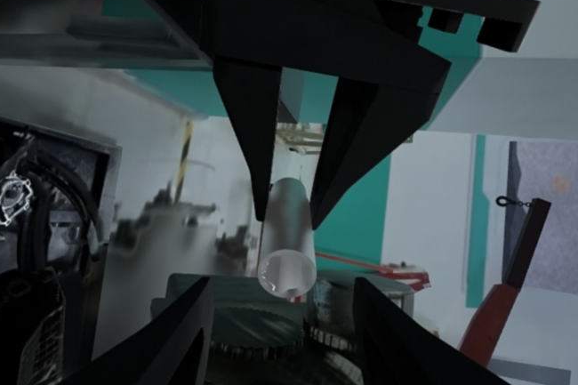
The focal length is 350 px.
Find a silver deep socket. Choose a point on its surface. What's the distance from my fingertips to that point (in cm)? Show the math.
Where the fingertips would meet: pixel (283, 292), depth ≈ 11.3 cm
Silver deep socket: pixel (292, 220), depth ≈ 13.7 cm
Ahead = object depth − fingertip depth = 13.7 − 11.3 = 2.4 cm
Right of the fingertips ≈ 0.4 cm
Down from the fingertips ≈ -1.9 cm
Distance = √(ahead² + right² + down²) = √(2.4² + 0.4² + (-1.9)²) = 3.1 cm
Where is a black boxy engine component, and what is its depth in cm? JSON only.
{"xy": [27, 326], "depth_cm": 72.3}
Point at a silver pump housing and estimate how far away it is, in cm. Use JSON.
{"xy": [15, 195], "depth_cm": 71.5}
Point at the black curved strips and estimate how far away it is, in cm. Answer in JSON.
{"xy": [61, 185], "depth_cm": 82.0}
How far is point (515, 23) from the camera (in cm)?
9.4
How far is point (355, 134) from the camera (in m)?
0.111
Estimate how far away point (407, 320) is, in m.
0.080
